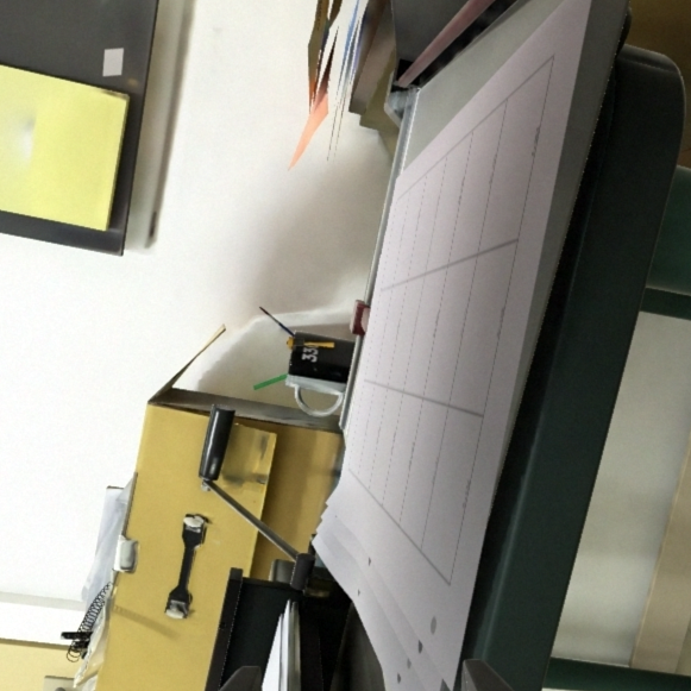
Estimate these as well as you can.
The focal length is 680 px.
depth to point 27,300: 108.2 cm
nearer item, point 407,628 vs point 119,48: Point 407,628
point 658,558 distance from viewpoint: 120.7 cm
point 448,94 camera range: 46.7 cm
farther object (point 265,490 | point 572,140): Point 265,490
